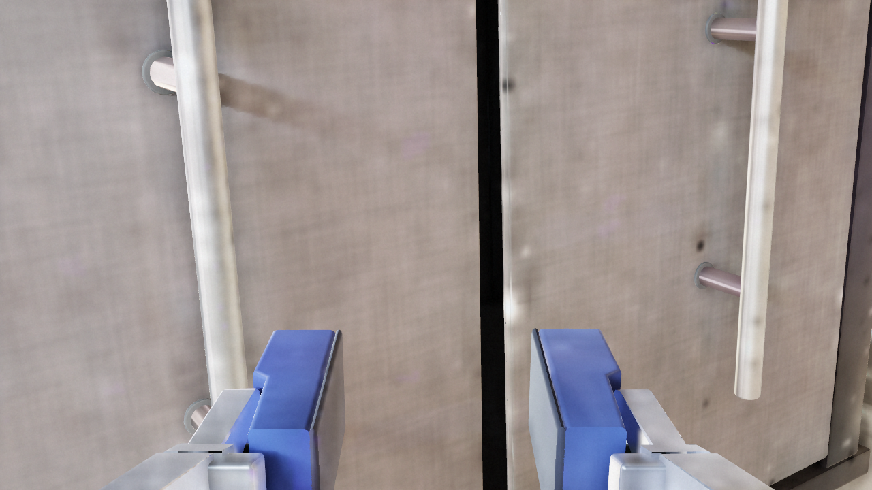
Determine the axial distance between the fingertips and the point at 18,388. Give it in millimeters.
It's 62 mm.
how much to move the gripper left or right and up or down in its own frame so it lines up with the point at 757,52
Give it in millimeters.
Go 113 mm to the right and 37 mm up.
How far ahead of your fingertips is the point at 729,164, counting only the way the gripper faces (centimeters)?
About 21 cm.
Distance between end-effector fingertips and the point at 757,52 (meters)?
0.22 m away.
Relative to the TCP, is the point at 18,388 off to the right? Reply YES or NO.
NO
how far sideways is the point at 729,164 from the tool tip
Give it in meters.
0.12 m to the right.
